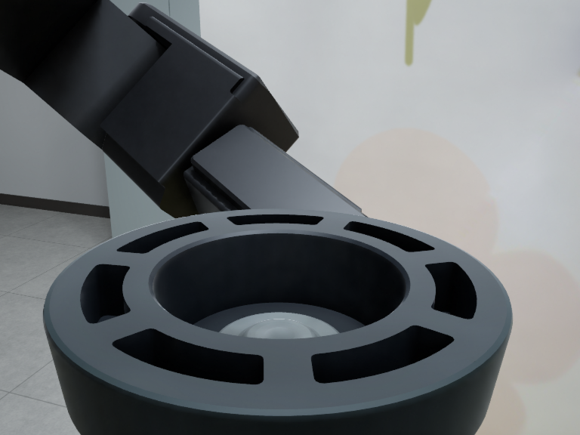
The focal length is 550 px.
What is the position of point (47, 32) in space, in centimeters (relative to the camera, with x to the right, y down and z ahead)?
(-16.3, -12.4, 36.6)

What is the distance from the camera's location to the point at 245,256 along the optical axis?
90 mm

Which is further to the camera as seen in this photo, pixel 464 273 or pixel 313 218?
pixel 313 218

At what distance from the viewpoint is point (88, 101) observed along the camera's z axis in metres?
0.39

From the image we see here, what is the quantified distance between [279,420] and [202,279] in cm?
4.3

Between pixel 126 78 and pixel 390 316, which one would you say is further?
pixel 126 78

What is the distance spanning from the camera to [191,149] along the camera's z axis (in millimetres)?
337

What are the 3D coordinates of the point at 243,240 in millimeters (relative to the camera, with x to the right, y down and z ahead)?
(-8, 4, 90)

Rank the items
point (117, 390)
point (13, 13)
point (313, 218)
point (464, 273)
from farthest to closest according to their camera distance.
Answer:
1. point (13, 13)
2. point (313, 218)
3. point (464, 273)
4. point (117, 390)

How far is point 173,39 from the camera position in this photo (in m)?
0.38

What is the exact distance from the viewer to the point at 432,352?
0.199ft

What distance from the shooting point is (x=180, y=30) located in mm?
383

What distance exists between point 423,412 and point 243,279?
46 mm

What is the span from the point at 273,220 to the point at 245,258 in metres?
0.01

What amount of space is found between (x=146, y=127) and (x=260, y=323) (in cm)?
29.9

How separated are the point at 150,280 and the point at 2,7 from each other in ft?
1.02

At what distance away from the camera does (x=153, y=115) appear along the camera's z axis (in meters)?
0.36

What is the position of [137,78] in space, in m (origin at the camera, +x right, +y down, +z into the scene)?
(-0.109, -0.100, 0.391)

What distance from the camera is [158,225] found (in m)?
0.09

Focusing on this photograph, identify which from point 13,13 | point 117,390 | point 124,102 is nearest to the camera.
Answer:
point 117,390

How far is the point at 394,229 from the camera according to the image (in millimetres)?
91

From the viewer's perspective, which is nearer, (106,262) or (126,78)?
(106,262)

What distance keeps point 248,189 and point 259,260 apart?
0.22 m
